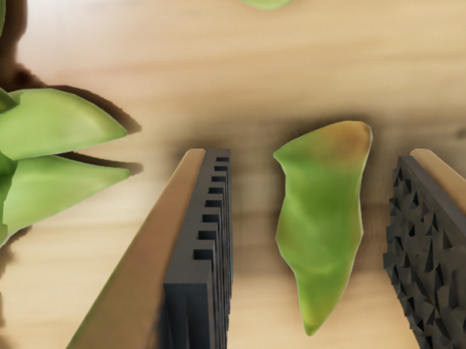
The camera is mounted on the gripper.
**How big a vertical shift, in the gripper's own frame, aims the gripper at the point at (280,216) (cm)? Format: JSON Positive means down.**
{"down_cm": 0.4}

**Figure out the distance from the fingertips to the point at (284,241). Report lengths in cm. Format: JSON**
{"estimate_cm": 1.1}

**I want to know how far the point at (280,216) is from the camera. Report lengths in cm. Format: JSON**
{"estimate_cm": 9.1}

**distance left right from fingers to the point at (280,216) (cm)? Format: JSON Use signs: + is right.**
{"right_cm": -0.4}

